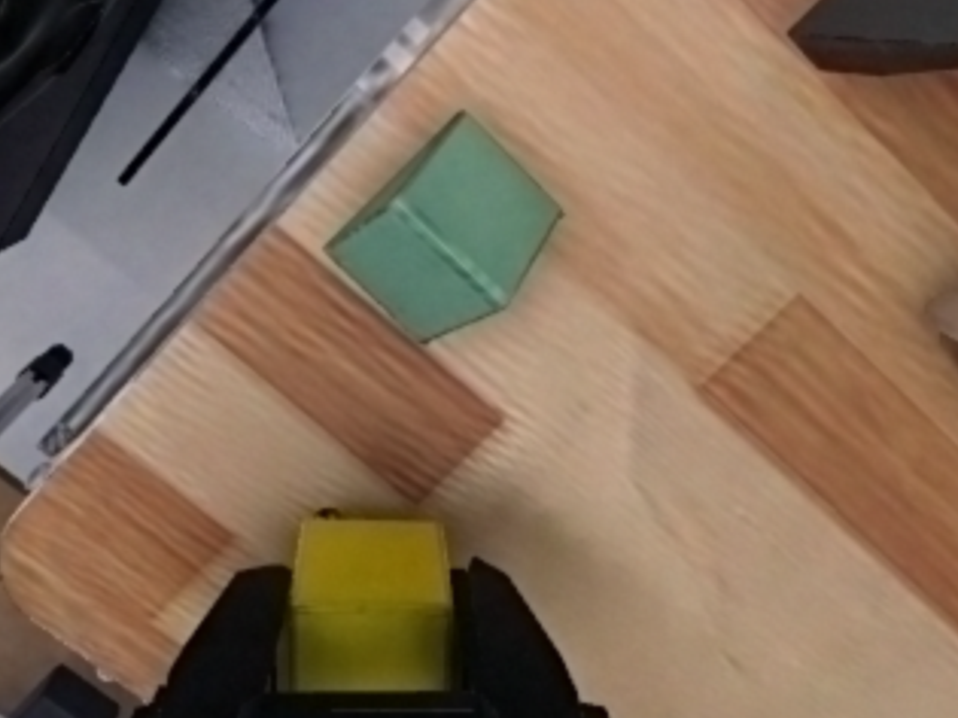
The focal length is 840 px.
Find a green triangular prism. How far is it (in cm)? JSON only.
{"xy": [472, 214], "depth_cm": 15.6}
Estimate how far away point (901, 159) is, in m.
0.166
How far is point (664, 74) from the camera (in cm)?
16.3
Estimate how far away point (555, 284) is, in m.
0.173
